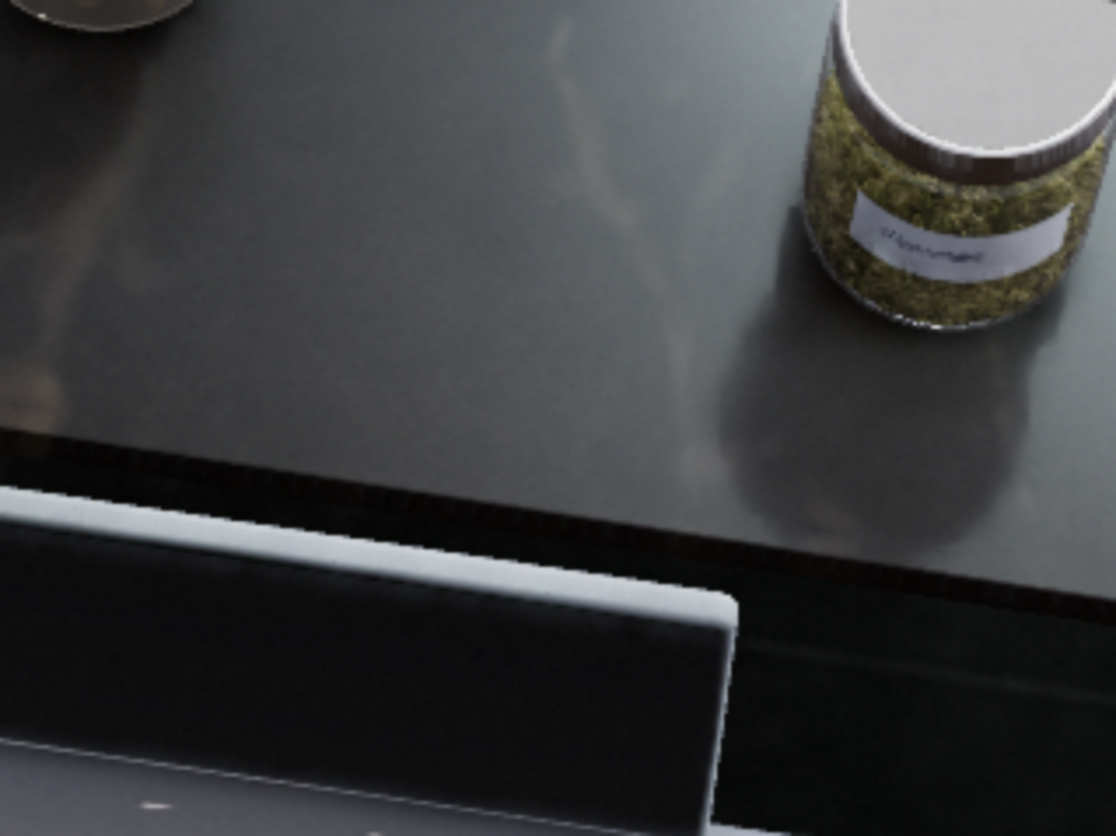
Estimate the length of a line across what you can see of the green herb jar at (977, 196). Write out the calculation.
True size ≈ 7.8 cm
Edges: (805, 153), (1090, 225)
Size in the image = √((1090 − 805)² + (225 − 153)²) = 294 px
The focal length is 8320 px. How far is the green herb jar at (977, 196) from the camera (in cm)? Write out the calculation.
Depth = focal length × true size / size in the image = 8320 × 7.8 / 294 = 220.7 cm
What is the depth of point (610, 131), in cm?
225.6
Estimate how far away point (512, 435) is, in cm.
222.3
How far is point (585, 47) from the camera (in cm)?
226.4
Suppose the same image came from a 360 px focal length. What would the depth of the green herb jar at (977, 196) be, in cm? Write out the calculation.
Depth = focal length × true size / size in the image = 360 × 7.8 / 294 = 9.6 cm
